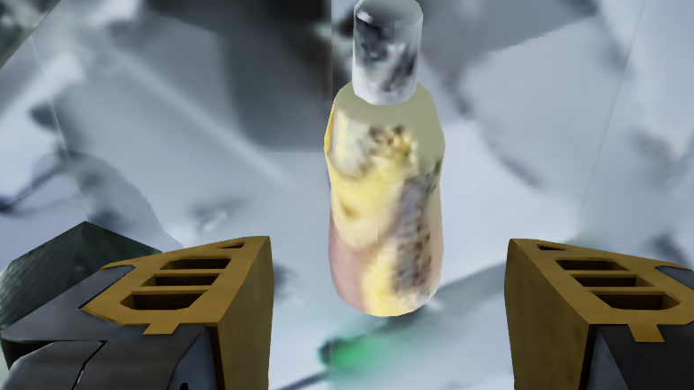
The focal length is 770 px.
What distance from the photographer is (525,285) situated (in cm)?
14.0

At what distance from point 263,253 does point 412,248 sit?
4.7 cm

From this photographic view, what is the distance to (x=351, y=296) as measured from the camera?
19.6cm

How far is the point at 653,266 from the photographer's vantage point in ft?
0.421

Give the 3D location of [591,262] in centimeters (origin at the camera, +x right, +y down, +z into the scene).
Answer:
(4.3, 1.2, 13.5)

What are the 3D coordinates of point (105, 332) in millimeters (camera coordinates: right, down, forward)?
(-30, 17, 95)

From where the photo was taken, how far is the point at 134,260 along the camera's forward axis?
0.135 m

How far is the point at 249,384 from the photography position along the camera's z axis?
12.4cm

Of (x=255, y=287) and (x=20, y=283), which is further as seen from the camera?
(x=20, y=283)

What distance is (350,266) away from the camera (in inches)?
7.42

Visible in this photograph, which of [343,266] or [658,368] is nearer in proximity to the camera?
[658,368]

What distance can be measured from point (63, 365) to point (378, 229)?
0.101 m

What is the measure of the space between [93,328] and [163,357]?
0.016m

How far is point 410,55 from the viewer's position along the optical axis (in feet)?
0.511

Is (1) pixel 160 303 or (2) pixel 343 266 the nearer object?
(1) pixel 160 303

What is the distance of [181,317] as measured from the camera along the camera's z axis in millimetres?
101
